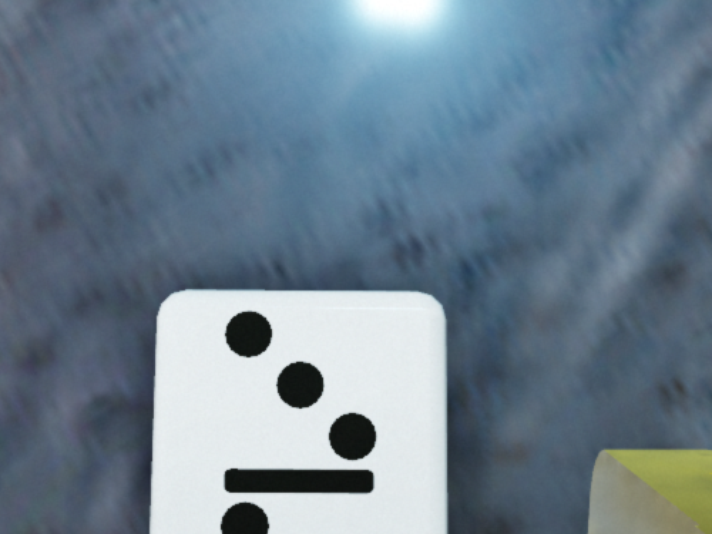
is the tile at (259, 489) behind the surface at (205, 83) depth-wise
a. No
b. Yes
a
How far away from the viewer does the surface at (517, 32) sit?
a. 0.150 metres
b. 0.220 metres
a
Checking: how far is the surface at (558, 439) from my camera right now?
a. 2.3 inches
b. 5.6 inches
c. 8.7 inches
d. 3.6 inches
b
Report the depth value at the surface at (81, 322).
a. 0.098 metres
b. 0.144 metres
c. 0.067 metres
b
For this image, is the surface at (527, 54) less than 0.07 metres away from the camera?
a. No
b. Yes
a
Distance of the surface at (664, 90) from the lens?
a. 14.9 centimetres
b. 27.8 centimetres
a
